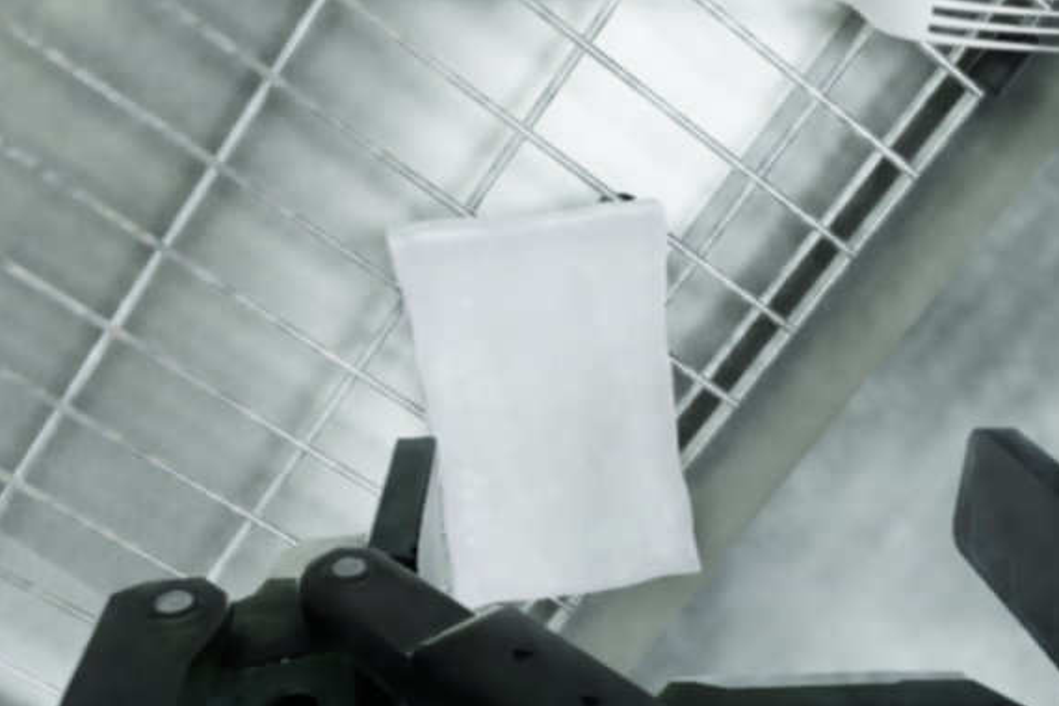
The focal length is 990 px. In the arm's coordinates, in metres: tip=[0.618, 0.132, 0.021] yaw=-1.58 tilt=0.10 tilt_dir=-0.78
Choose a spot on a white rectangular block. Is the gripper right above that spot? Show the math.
White rectangular block: pixel (495, 350)
Going straight down, the gripper lands at: (599, 329)
Offset right in the image: about -0.028 m
Offset up in the image: about -0.005 m
Image right, in the arm's axes = (cos(yaw), sin(yaw)) = (cos(-1.58), sin(-1.58)) = (-0.009, -1.000)
Image up, in the arm's axes = (-sin(yaw), cos(yaw)) = (1.000, -0.009)
Move = offset right * image right + offset up * image up = -0.028 * (-0.009, -1.000) + (-0.005) * (1.000, -0.009) = (-0.005, 0.028) m
New position = tip + move = (0.618, 0.132) + (-0.005, 0.028) = (0.613, 0.160) m
Distance to move = sqrt((-0.005)^2 + 0.028^2) = 0.028 m
Lined up (within 0.02 m)? 0.028 >= 0.02, so no
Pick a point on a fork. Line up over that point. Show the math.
Fork: pixel (890, 15)
Going straight down, the gripper lands at: (599, 329)
Offset right in the image: about 0.078 m
Offset up in the image: about 0.078 m
Image right, in the arm's axes = (cos(yaw), sin(yaw)) = (cos(-1.58), sin(-1.58)) = (-0.009, -1.000)
Image up, in the arm's axes = (-sin(yaw), cos(yaw)) = (1.000, -0.009)
Move = offset right * image right + offset up * image up = 0.078 * (-0.009, -1.000) + 0.078 * (1.000, -0.009) = (0.077, -0.079) m
New position = tip + move = (0.618, 0.132) + (0.077, -0.079) = (0.695, 0.053) m
Distance to move = sqrt(0.077^2 + (-0.079)^2) = 0.110 m
Lined up already (within 0.02 m)? 0.110 >= 0.02, so no
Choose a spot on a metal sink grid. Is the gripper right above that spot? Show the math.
Metal sink grid: pixel (998, 75)
Going straight down, the gripper lands at: (599, 329)
Offset right in the image: about 0.111 m
Offset up in the image: about 0.062 m
Image right, in the arm's axes = (cos(yaw), sin(yaw)) = (cos(-1.58), sin(-1.58)) = (-0.009, -1.000)
Image up, in the arm's axes = (-sin(yaw), cos(yaw)) = (1.000, -0.009)
Move = offset right * image right + offset up * image up = 0.111 * (-0.009, -1.000) + 0.062 * (1.000, -0.009) = (0.061, -0.112) m
New position = tip + move = (0.618, 0.132) + (0.061, -0.112) = (0.679, 0.020) m
Distance to move = sqrt(0.061^2 + (-0.112)^2) = 0.128 m
Lined up (within 0.02 m)? 0.128 >= 0.02, so no
